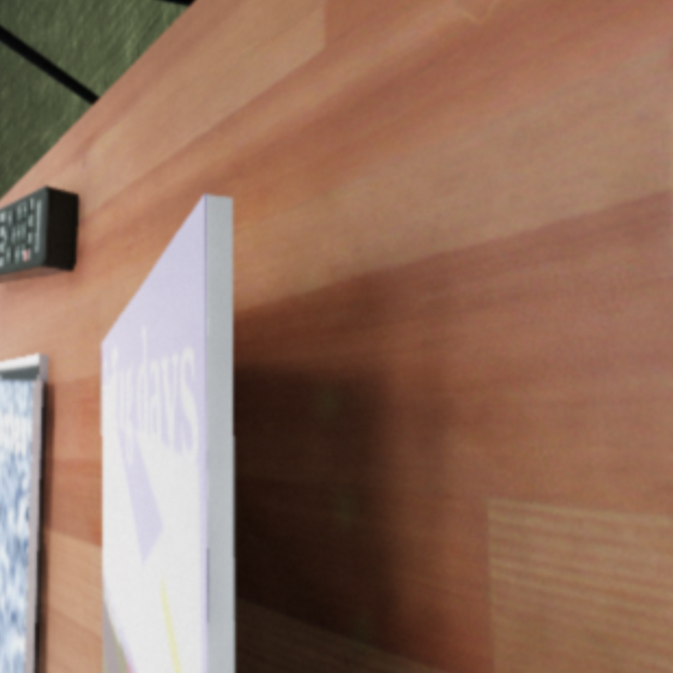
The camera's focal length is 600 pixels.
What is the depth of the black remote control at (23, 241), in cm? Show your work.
Real span ≈ 4.7 cm
Edges: (23, 198), (23, 278)
Span in pixels = 278 - 198 = 80 px
Depth = focal length × real span / span in pixels = 600 × 4.7 / 80 = 35.2 cm
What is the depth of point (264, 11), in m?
0.20
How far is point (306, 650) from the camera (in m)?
0.18
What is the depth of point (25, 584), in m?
0.35
